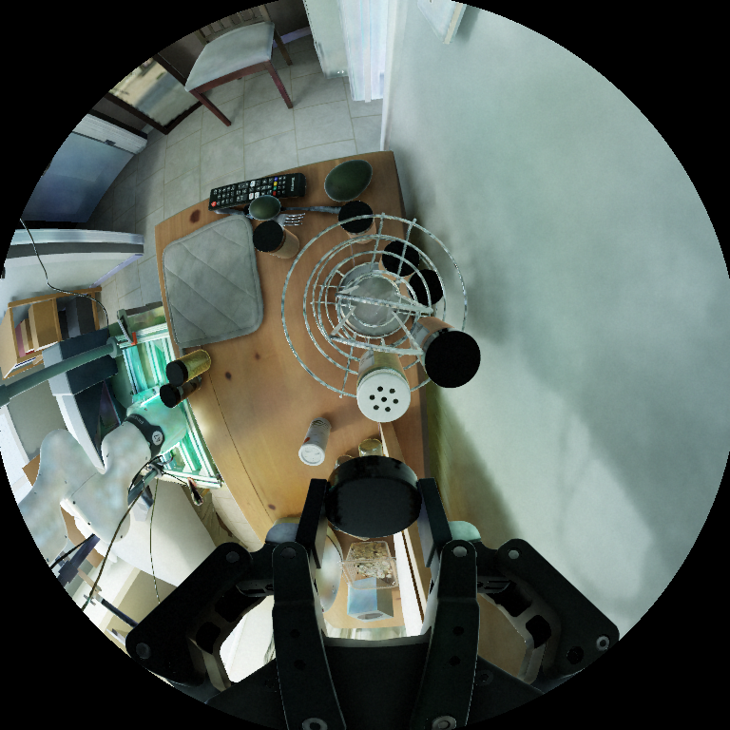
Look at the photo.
the grey quilted mat seen at (213, 278) horizontal offset from tool tip: Left: 269 mm
the white bottle seen at (310, 451) horizontal offset from tool tip: Left: 89 mm
the wire rack seen at (365, 300) horizontal offset from tool tip: Left: 3 mm
the avocado seen at (345, 177) horizontal offset from tool tip: Left: 31 mm
the avocado seen at (345, 177) axial distance ahead of gripper: 264 mm
the white bottle seen at (310, 451) approach depth from the gripper tips: 236 mm
wrist frame vert delta from the gripper axis to the avocado seen at (345, 177): Up: 257 mm
